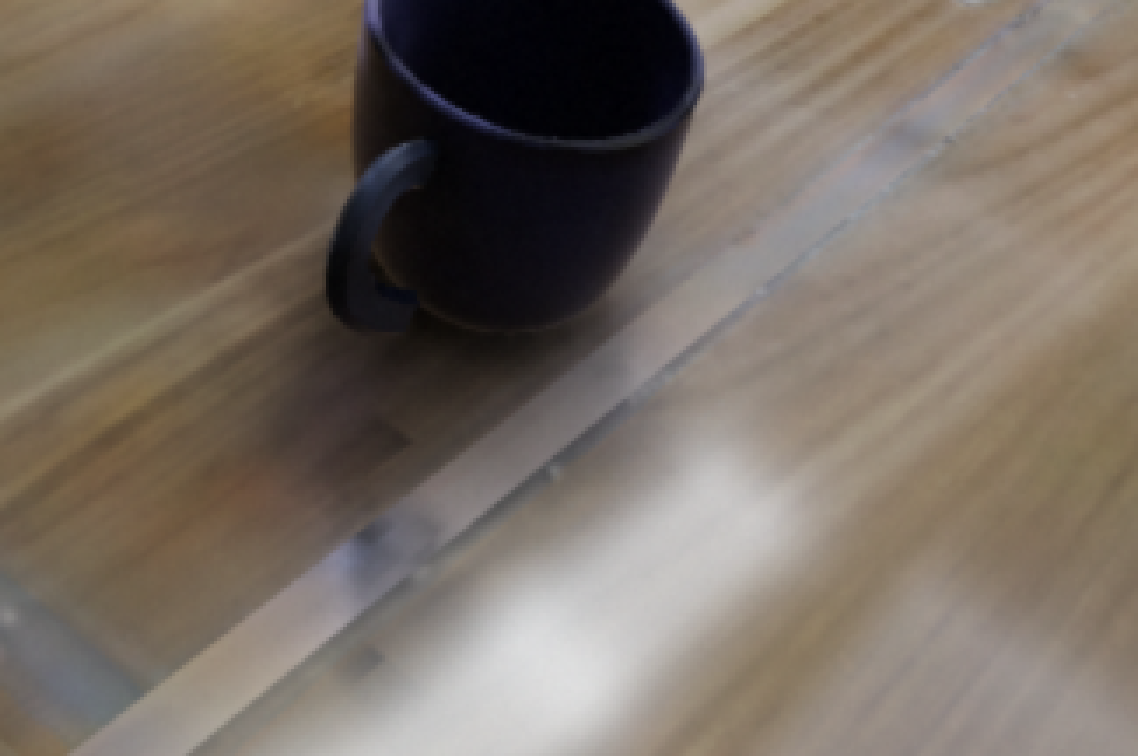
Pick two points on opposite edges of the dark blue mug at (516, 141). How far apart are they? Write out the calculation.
Actual span ≈ 8.3 cm
Endpoints: (350, 117), (675, 164)
Apparent span = sqrt((675 - 350)^2 + (164 - 117)^2) = 328 px
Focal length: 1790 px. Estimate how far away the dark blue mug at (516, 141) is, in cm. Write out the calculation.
Distance = focal length * actual span / apparent span = 1790 * 8.3 / 328 = 45.3 cm
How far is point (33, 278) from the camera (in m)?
0.45
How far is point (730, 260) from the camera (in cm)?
52.5
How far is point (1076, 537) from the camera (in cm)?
47.6
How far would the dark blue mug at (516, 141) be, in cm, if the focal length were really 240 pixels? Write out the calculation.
Distance = focal length * actual span / apparent span = 240 * 8.3 / 328 = 6.1 cm
